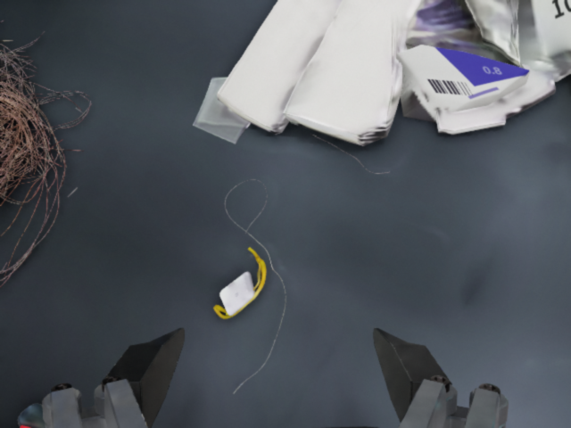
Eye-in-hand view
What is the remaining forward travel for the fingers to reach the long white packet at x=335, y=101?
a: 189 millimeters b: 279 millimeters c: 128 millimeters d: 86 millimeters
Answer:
c
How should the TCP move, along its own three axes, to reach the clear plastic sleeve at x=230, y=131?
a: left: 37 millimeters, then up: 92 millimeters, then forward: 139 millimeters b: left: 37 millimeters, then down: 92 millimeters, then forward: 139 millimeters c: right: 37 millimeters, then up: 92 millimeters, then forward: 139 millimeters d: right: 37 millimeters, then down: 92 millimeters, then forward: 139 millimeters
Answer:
a
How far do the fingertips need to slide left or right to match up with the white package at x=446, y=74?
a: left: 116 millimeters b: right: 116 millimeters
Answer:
b
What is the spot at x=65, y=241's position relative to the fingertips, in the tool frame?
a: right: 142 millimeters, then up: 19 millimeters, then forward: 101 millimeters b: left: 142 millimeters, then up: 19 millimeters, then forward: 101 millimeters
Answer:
b
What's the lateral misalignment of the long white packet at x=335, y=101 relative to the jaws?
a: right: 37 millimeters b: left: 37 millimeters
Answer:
a
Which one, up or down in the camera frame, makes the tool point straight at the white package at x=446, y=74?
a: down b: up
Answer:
b
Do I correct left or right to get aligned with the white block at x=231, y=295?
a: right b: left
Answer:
b
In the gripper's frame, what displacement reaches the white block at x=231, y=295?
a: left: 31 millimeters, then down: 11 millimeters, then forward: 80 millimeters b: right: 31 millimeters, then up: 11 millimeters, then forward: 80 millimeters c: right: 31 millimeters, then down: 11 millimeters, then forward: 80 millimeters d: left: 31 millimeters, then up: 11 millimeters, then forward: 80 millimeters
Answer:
a
